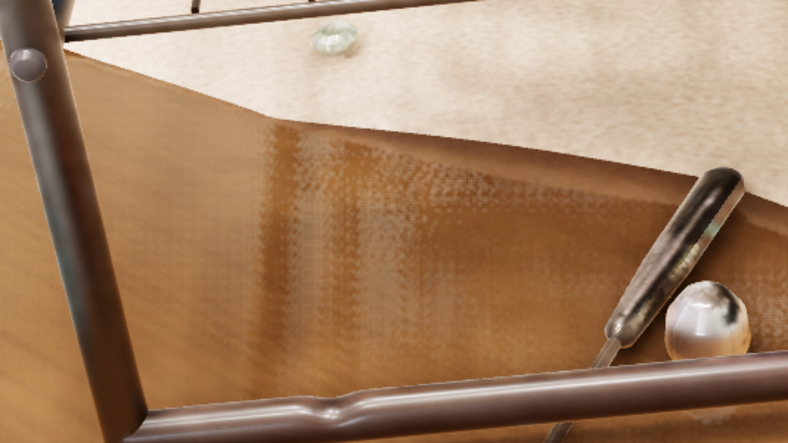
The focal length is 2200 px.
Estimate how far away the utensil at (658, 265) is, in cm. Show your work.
Real size ≈ 1.4 cm
Endpoints: (645, 256), (681, 281)
Size in the image = √((681 - 645)² + (281 - 256)²) = 44 px
Distance = focal length × real size / size in the image = 2200 × 1.4 / 44 = 70.0 cm
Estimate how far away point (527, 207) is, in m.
0.732
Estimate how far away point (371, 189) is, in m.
0.749
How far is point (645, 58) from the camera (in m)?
0.794
